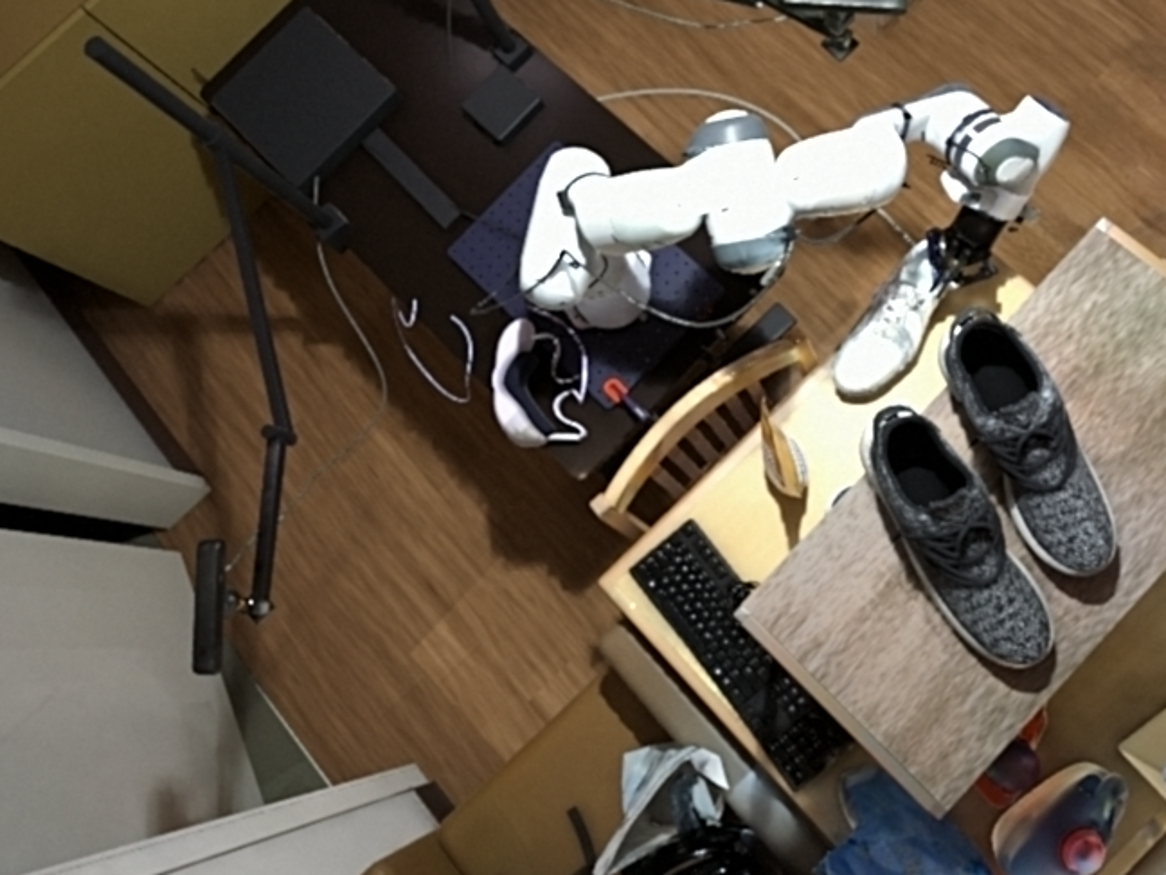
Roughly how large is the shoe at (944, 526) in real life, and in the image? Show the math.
Actual size ≈ 29.8 cm
Opposite edges: (881, 408), (1019, 667)
Size in the image = sqrt((1019 - 881)^2 + (667 - 408)^2) = 293 px
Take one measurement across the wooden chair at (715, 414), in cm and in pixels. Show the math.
Actual size ≈ 45.9 cm
Opposite edges: (606, 522), (800, 331)
Size in the image = sqrt((800 - 606)^2 + (522 - 331)^2) = 272 px
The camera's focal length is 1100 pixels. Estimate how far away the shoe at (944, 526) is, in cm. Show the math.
Distance = focal length * actual size / size in the image = 1100 * 29.8 / 293 = 111.9 cm
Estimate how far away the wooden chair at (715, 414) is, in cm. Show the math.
Distance = focal length * actual size / size in the image = 1100 * 45.9 / 272 = 185.6 cm
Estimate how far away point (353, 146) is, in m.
2.221
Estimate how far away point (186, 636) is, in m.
2.681
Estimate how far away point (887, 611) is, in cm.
121.1
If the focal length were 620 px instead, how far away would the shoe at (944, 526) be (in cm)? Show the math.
Distance = focal length * actual size / size in the image = 620 * 29.8 / 293 = 63.1 cm
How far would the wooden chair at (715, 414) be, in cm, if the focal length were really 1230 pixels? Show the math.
Distance = focal length * actual size / size in the image = 1230 * 45.9 / 272 = 207.6 cm
